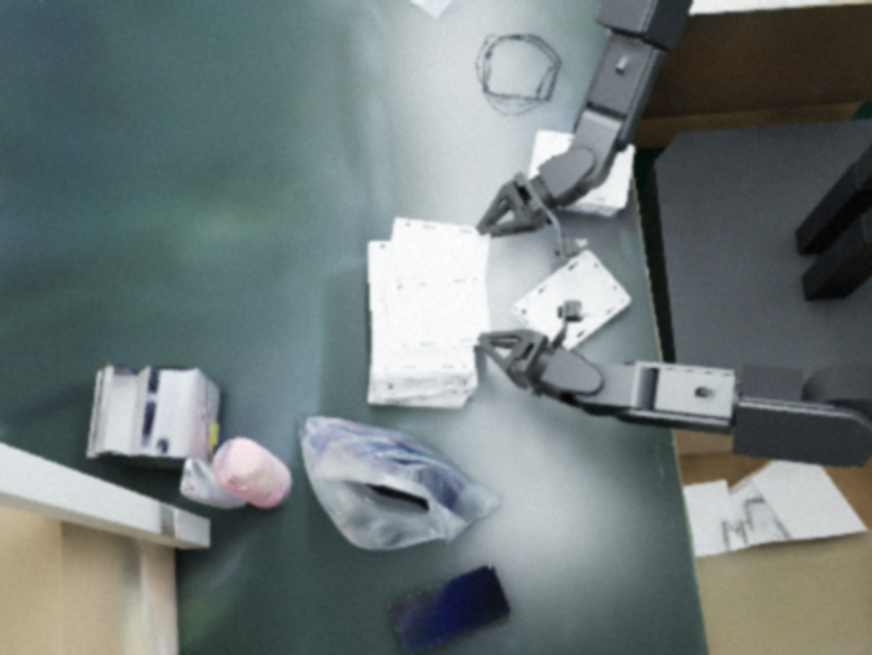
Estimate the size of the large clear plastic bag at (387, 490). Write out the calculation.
True size ~ 26.8 cm
Edges: (308, 473), (486, 512)
Size in the image = sqrt((486 - 308)**2 + (512 - 473)**2) = 182 px
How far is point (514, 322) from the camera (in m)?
1.678
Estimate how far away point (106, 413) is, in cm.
153.1
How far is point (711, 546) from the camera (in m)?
2.125
